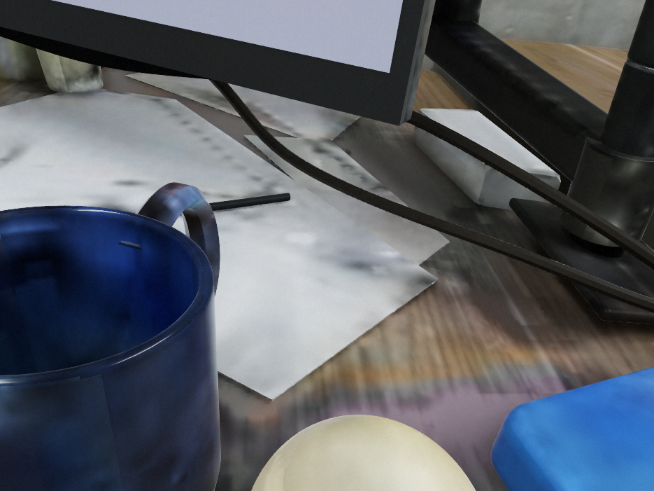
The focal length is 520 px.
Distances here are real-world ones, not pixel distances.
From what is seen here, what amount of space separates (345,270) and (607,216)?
162 mm

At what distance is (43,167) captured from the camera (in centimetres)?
40.6

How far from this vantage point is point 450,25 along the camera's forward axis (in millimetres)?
438

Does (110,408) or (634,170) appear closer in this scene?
(110,408)

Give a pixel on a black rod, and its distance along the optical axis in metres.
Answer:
[267, 199], 0.385 metres

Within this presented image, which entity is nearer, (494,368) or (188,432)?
(188,432)

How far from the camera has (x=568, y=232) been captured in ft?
1.172

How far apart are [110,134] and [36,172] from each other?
3.55 inches

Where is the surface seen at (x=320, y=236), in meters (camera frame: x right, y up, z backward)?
(-0.005, 0.006, -0.359)

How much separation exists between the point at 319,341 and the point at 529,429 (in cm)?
11.0

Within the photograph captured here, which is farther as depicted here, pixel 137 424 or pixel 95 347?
pixel 95 347

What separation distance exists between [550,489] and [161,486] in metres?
0.131

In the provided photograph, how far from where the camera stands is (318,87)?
0.779 ft

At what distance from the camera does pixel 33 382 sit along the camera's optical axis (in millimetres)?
115

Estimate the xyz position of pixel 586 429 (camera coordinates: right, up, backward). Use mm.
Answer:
(100, -71, -201)

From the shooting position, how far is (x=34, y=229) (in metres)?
0.177

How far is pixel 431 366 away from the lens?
10.59 inches

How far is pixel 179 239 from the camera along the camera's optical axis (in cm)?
16.9
